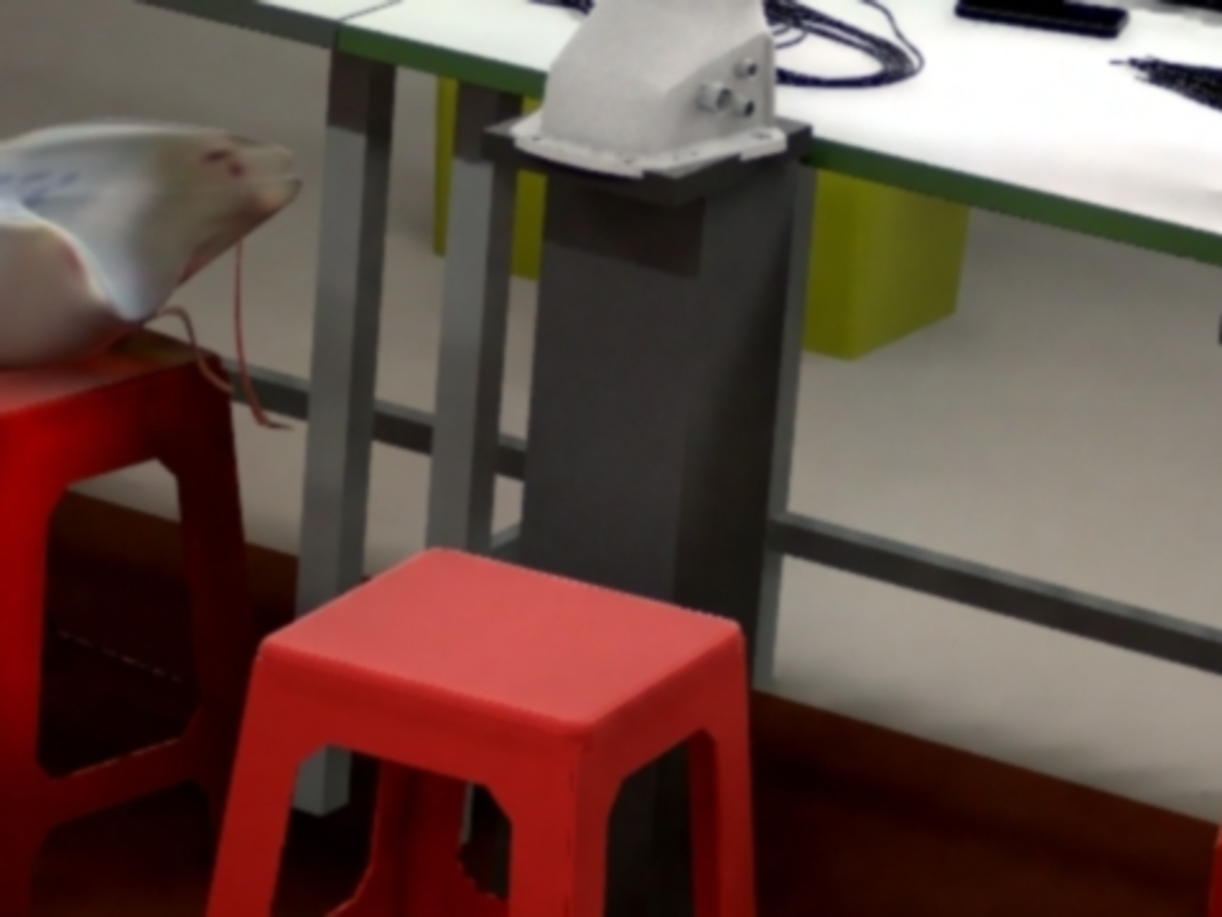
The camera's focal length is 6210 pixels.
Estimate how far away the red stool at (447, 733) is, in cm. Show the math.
True span ≈ 38.2 cm
Edge pixels: (239, 733), (747, 733)
Apparent span = 747 − 239 = 508 px
Depth = focal length × true span / apparent span = 6210 × 38.2 / 508 = 467.0 cm
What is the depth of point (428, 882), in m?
4.791
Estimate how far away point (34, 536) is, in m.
4.913
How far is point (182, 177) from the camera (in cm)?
495.3
